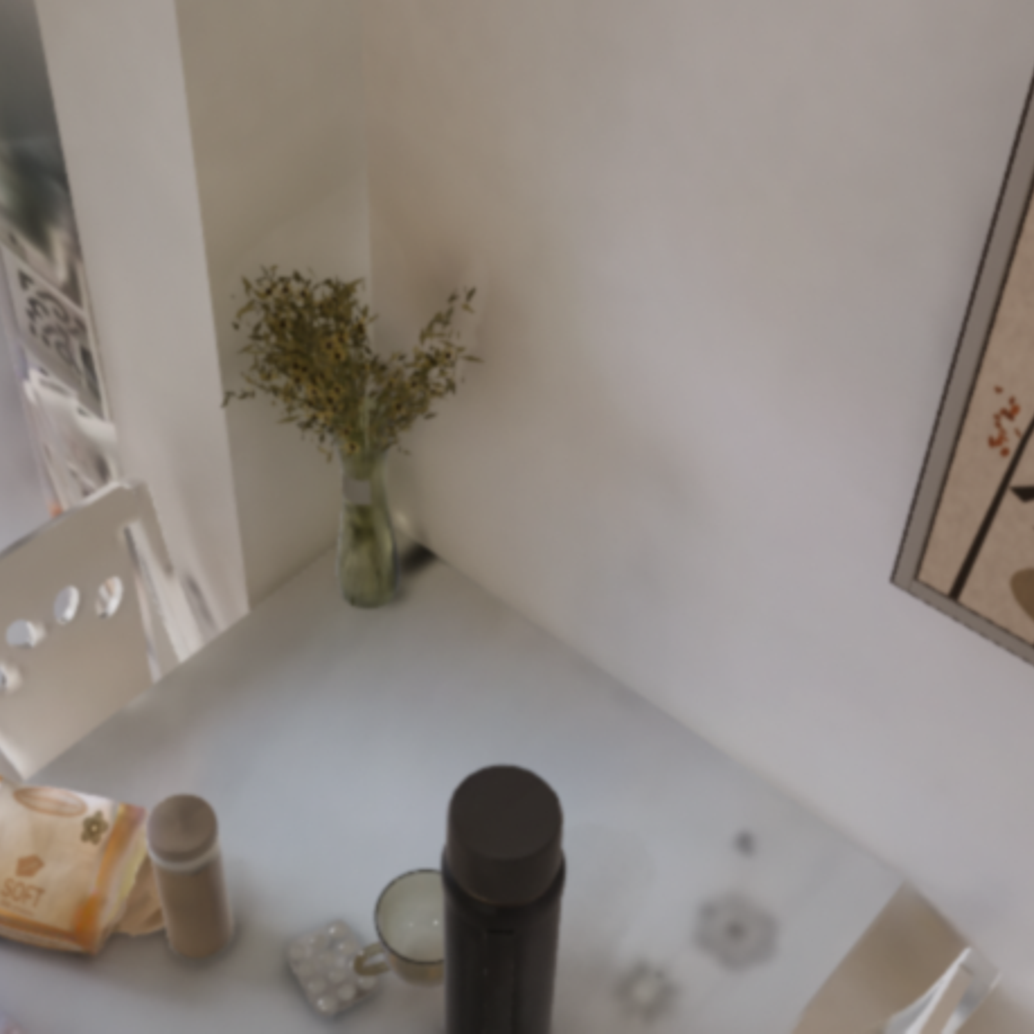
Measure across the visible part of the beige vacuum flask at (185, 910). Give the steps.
Real span ≈ 6.9 cm
Endpoints: (162, 915), (229, 901)
Apparent span = √((229 − 162)² + (915 − 901)²) = 68 px
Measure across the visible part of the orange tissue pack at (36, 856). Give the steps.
Real span ≈ 15.5 cm
Endpoints: (17, 939), (52, 788)
Apparent span = √((52 − 17)² + (939 − 788)²) = 155 px
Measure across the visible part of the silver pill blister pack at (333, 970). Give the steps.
Real span ≈ 8.5 cm
Endpoints: (313, 932), (352, 1004)
Apparent span = √((352 − 313)² + (1004 − 932)²) = 82 px
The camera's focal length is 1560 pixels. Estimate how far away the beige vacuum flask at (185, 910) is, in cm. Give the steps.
Distance from the camera = focal length × real span ÷ apparent span = 1560 × 6.9 ÷ 68 = 158.3 cm
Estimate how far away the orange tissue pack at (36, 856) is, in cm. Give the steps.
Distance from the camera = focal length × real span ÷ apparent span = 1560 × 15.5 ÷ 155 = 156.0 cm
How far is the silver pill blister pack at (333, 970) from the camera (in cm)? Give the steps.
Distance from the camera = focal length × real span ÷ apparent span = 1560 × 8.5 ÷ 82 = 161.7 cm
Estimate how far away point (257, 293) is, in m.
1.65
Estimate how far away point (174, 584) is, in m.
2.02
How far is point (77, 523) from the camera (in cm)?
188.0
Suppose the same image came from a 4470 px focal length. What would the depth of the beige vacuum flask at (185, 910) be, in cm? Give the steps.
Distance from the camera = focal length × real span ÷ apparent span = 4470 × 6.9 ÷ 68 = 453.6 cm
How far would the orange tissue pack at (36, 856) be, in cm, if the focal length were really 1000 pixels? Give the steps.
Distance from the camera = focal length × real span ÷ apparent span = 1000 × 15.5 ÷ 155 = 100.0 cm
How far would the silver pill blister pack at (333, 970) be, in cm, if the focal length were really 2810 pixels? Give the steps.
Distance from the camera = focal length × real span ÷ apparent span = 2810 × 8.5 ÷ 82 = 291.3 cm
